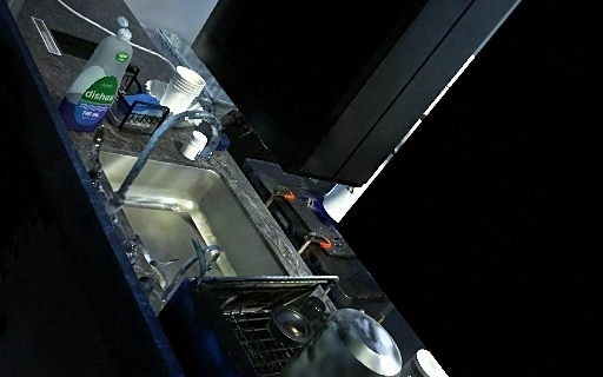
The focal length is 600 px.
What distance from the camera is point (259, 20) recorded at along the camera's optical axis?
2.701 feet

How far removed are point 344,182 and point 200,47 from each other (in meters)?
0.31

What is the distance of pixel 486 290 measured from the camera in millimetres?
545

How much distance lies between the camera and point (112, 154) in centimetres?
143.6

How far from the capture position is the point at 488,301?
0.54 m

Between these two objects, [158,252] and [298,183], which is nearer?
[158,252]

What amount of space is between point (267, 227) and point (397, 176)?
974 millimetres

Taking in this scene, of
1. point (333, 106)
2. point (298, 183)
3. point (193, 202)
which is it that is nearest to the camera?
point (333, 106)

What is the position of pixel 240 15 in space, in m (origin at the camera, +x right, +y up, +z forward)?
(-0.085, 0.243, 0.851)

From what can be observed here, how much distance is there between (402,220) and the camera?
611 millimetres

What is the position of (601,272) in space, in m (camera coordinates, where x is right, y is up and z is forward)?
(0.240, -0.068, 0.485)

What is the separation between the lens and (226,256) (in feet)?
5.25

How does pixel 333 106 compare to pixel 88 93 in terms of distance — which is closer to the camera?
pixel 333 106

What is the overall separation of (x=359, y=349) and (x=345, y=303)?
0.72m

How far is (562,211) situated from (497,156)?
77 millimetres

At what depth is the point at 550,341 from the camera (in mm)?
504

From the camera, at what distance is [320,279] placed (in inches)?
47.14
